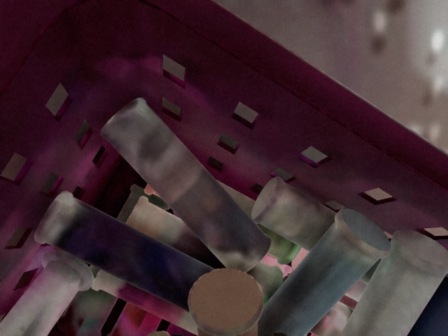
The taupe spool near <141, 128> lies ahead of the gripper tips, along the gripper axis, by 21 millimetres.
The spot at <264, 317> lies ahead of the gripper tips, along the gripper axis, by 16 millimetres.
The navy spool near <87, 229> lies ahead of the gripper tips, along the gripper axis, by 12 millimetres.
The spot at <125, 320> lies ahead of the gripper tips, along the gripper axis, by 30 millimetres.
The spot at <344, 192> lies ahead of the gripper tips, along the gripper axis, by 20 millimetres.
